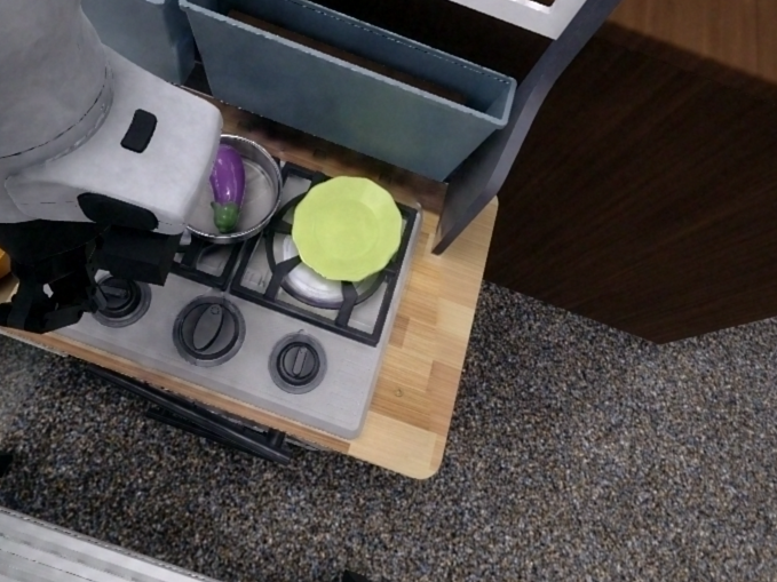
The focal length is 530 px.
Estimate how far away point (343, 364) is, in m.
0.45
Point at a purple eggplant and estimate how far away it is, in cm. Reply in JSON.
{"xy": [230, 199], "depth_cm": 44.5}
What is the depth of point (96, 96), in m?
0.21
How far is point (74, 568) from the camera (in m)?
0.36
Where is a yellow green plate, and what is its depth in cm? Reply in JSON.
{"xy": [332, 238], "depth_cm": 46.9}
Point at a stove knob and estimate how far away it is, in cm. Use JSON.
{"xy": [199, 333], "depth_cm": 42.3}
